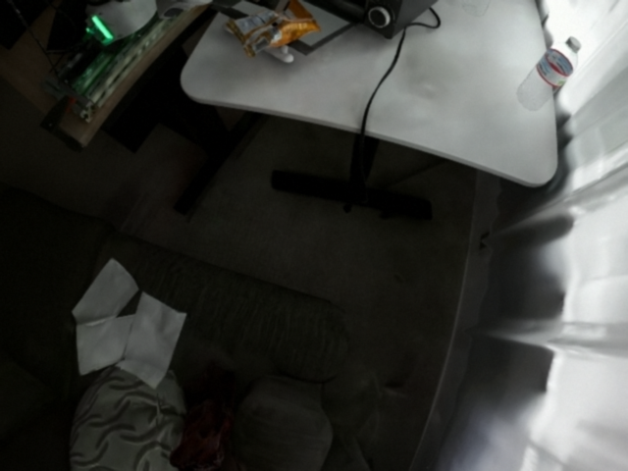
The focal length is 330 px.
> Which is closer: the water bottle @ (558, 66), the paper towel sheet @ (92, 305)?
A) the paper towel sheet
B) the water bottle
B) the water bottle
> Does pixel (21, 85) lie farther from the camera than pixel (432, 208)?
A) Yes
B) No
B) No
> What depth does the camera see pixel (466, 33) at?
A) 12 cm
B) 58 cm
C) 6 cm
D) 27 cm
B) 58 cm
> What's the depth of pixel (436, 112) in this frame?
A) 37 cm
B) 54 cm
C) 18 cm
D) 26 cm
B) 54 cm
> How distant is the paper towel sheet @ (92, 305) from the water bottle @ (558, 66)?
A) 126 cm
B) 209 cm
A) 126 cm
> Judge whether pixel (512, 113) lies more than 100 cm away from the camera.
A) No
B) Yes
A) No
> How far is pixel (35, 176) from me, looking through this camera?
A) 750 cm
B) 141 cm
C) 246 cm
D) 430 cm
B) 141 cm
